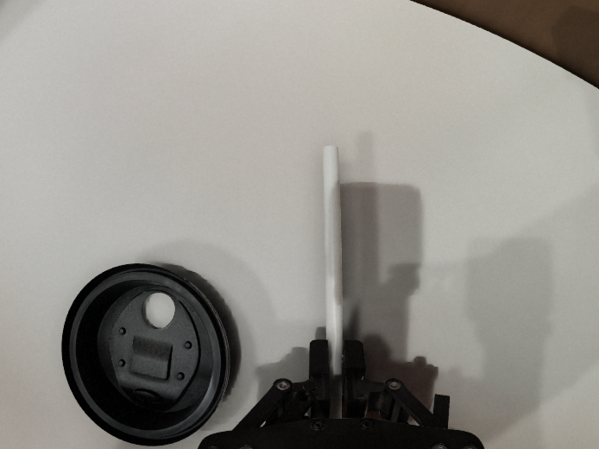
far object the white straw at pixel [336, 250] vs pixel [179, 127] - pixel [179, 127]
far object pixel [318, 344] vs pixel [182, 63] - pixel [182, 63]
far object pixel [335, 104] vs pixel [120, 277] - pixel [335, 104]
